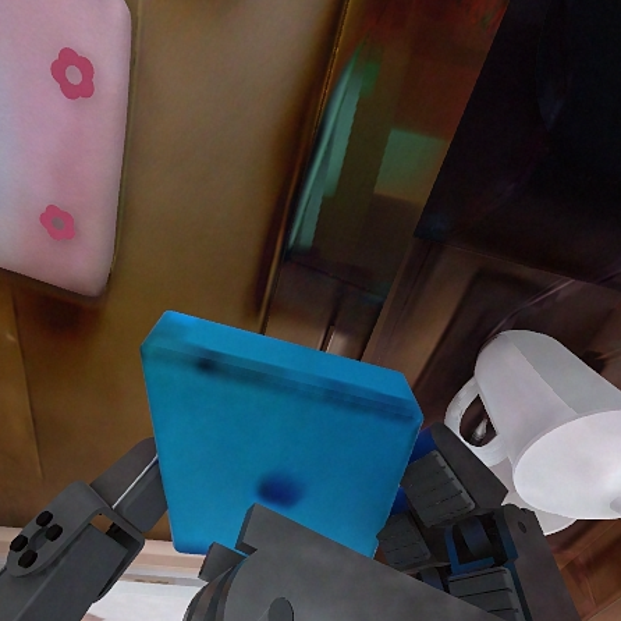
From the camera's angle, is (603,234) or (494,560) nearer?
(494,560)

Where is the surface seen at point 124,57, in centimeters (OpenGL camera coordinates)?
(-8.8, 11.8, -13.8)

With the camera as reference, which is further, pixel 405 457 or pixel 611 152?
pixel 611 152

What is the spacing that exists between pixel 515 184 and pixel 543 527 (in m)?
0.321

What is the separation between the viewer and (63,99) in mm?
140

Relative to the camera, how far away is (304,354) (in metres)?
0.104

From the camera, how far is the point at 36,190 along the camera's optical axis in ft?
0.520

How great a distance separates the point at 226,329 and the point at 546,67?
208 millimetres

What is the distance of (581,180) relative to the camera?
0.687 ft

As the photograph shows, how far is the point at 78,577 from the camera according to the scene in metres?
0.092

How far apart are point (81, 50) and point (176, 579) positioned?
46.3 centimetres

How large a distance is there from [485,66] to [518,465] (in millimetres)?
231

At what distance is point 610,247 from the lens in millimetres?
230

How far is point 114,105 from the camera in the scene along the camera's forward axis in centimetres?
14.3

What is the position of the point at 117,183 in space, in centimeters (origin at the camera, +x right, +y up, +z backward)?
(-10.7, 7.0, -16.4)

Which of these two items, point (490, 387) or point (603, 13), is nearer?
point (603, 13)

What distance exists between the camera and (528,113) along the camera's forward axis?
0.627ft
